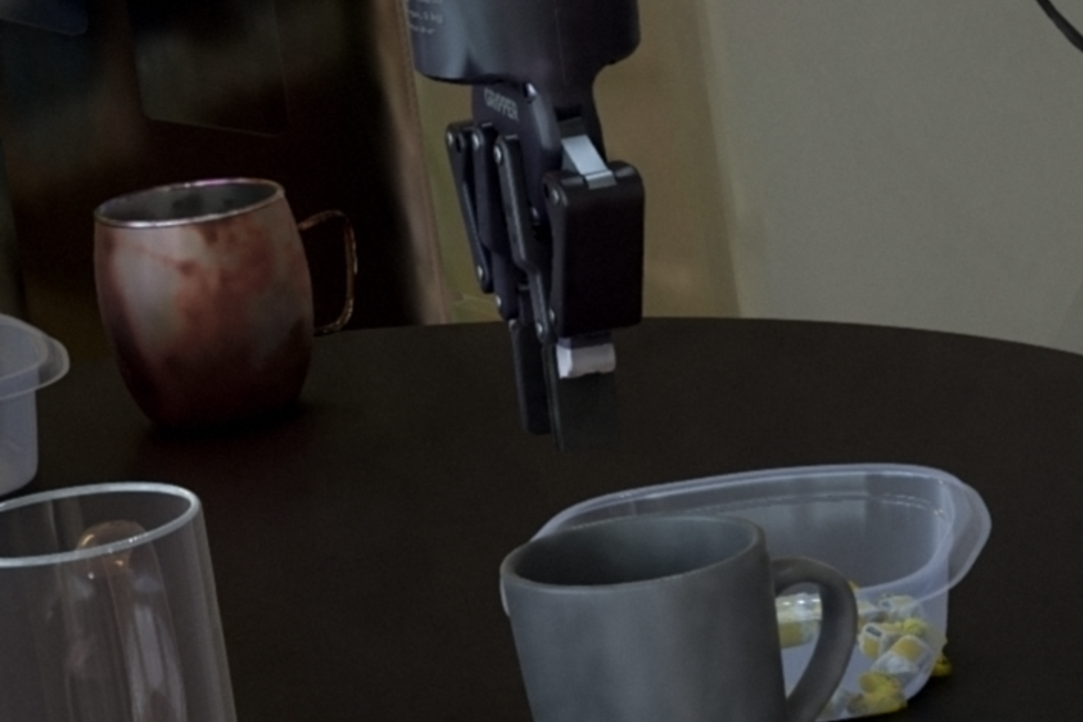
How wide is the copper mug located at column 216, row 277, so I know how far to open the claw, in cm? 12 cm
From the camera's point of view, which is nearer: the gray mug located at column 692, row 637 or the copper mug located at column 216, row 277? The gray mug
